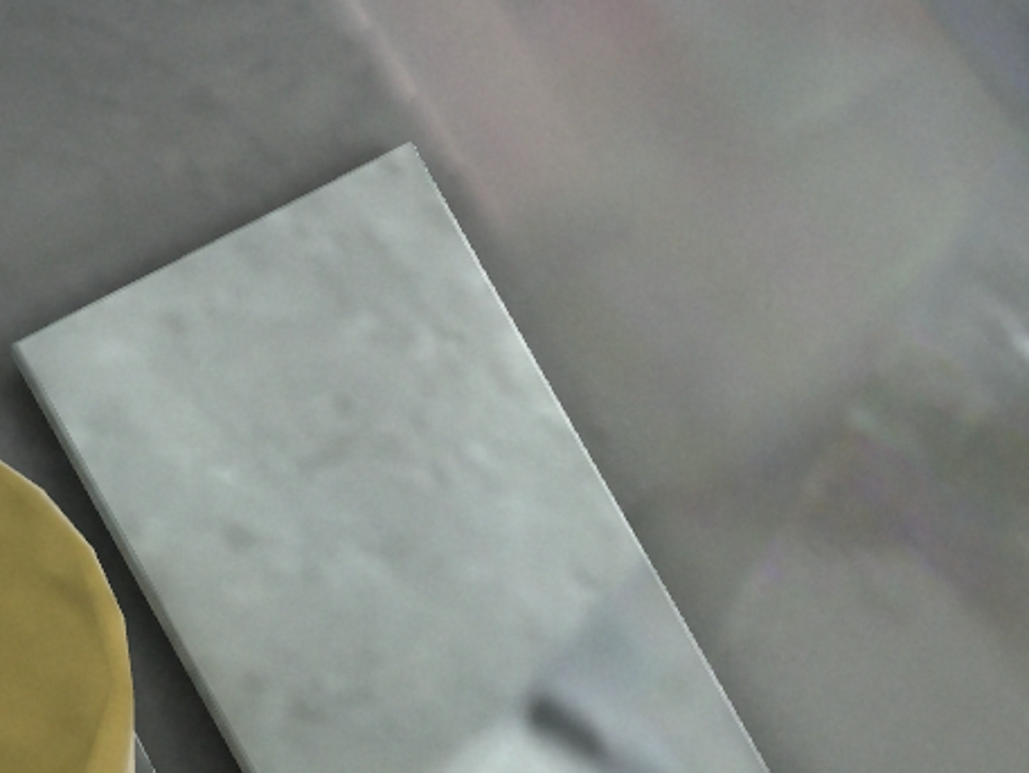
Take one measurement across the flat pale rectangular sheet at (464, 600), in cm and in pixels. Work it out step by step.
Actual size ≈ 5.5 cm
Opposite edges: (223, 735), (621, 513)
Size in pixels = √((621 - 223)² + (735 - 513)²) = 456 px
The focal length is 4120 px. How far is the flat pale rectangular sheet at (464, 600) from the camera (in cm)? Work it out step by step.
Depth = focal length · actual size / size in pixels = 4120 · 5.5 / 456 = 49.7 cm
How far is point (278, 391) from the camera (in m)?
0.489
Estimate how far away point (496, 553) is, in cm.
47.8
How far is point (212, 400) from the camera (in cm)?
48.8
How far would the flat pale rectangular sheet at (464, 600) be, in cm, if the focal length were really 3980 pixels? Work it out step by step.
Depth = focal length · actual size / size in pixels = 3980 · 5.5 / 456 = 48.0 cm
